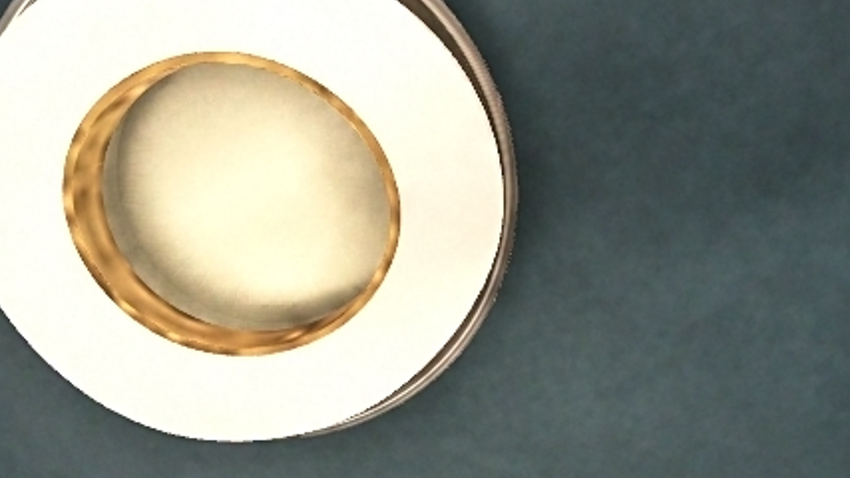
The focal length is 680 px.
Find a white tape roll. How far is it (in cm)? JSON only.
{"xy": [156, 22], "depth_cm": 15.1}
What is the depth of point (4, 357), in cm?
19.9
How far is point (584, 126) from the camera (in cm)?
18.1
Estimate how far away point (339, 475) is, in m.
0.21
